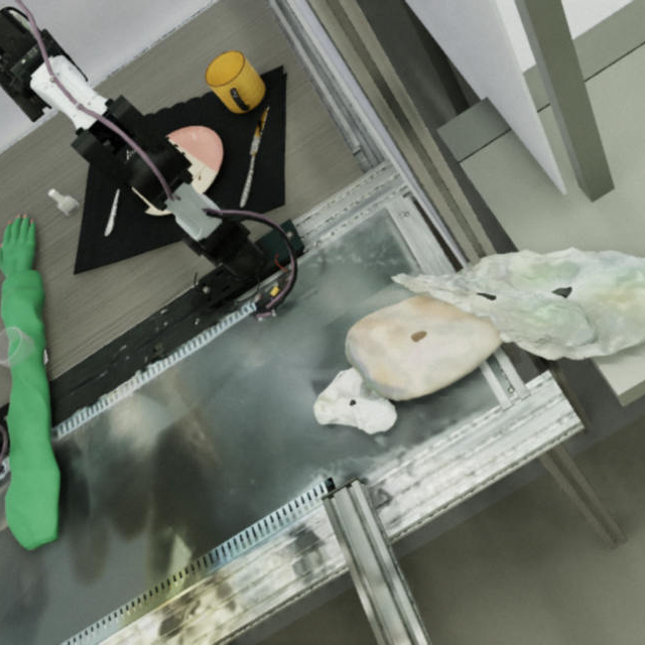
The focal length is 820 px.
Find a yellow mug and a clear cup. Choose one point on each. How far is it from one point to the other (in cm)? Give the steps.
Yellow mug: pixel (228, 73), depth ≈ 164.2 cm
Clear cup: pixel (3, 344), depth ≈ 151.9 cm
Gap across the image ≈ 66.5 cm
Depth gap = 164.2 - 151.9 = 12.3 cm
Total distance = √(gap across the image² + depth gap²) = √(66.5² + 12.3²) = 67.6 cm
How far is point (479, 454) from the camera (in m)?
1.13
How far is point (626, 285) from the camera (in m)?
1.10
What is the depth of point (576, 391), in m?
1.93
